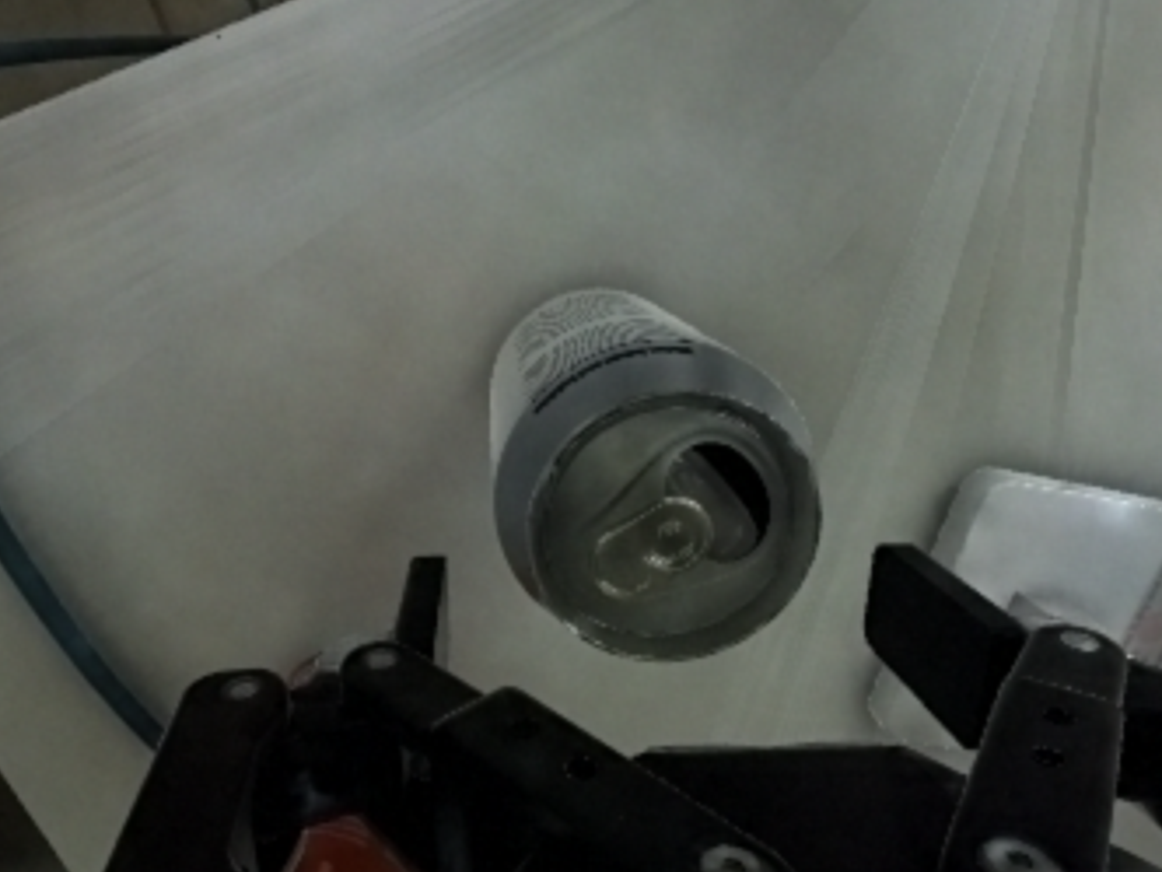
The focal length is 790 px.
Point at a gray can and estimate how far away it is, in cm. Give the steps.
Position in the image: (614, 478)
Edge pixels: (494, 474), (815, 474)
Size in pixels = 815 - 494 = 321 px
True size ≈ 5.9 cm
Depth = focal length · true size / size in pixels = 790 · 5.9 / 321 = 14.5 cm
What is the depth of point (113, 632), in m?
0.290
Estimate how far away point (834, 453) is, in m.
0.268
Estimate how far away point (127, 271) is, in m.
0.246
